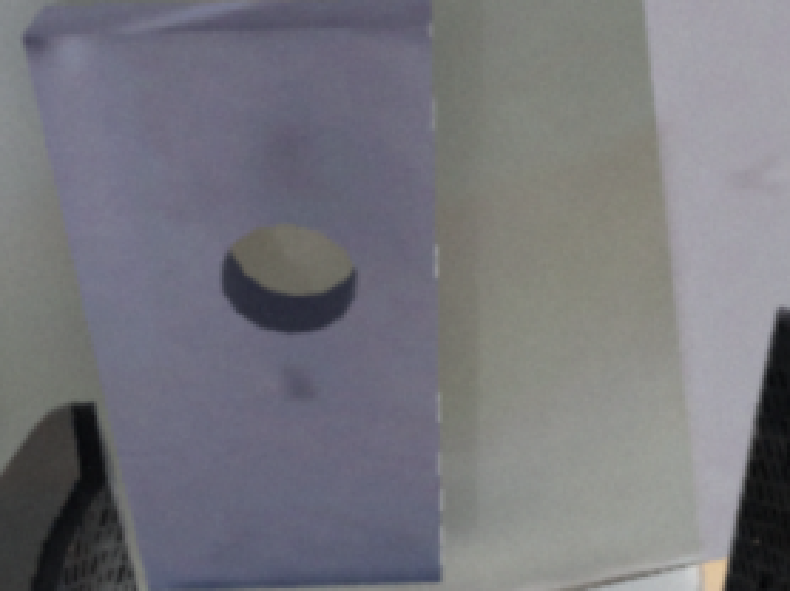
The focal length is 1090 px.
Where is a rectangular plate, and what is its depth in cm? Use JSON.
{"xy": [208, 117], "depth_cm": 13.5}
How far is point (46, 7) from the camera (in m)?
0.135
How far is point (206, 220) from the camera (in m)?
0.144
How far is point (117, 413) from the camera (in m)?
0.163
